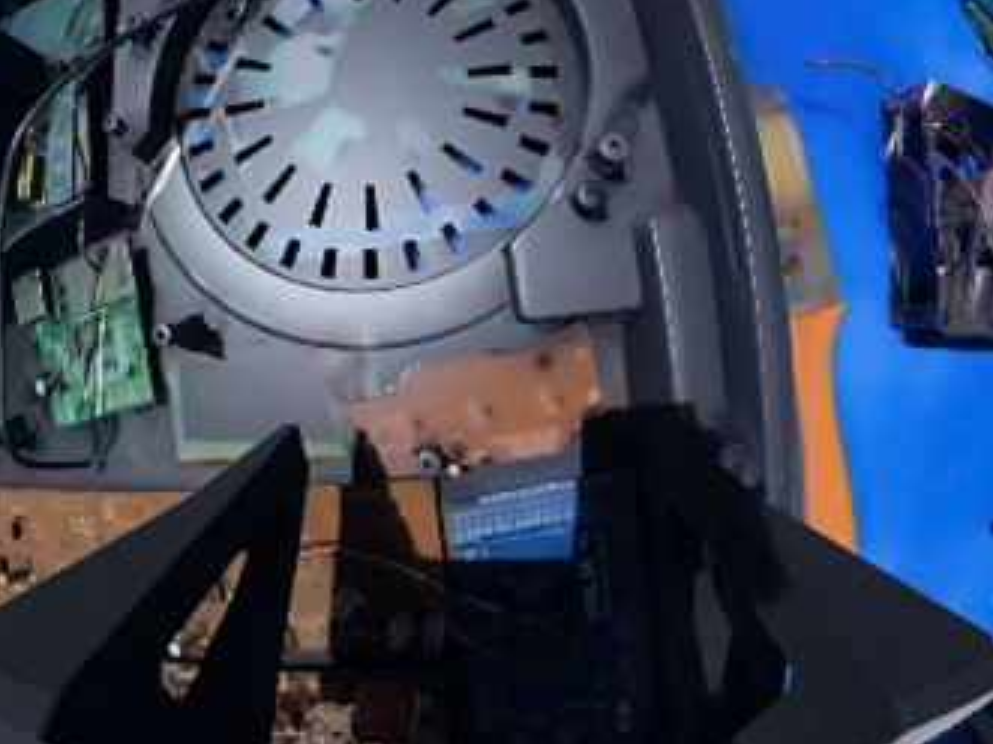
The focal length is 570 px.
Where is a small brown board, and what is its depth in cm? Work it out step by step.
Location: (526, 394)
Endpoints: (357, 440), (596, 379)
Span in pixels = sqrt((596 - 357)**2 + (440 - 379)**2) = 247 px
Actual span ~ 6.1 cm
Depth = focal length * actual span / span in pixels = 570 * 6.1 / 247 = 14.1 cm
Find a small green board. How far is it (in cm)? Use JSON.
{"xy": [67, 313], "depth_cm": 13.7}
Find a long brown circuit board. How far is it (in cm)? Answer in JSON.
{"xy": [358, 589], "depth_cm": 13.6}
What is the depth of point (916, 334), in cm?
15.0
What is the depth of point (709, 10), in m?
0.104
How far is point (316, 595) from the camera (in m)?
0.136
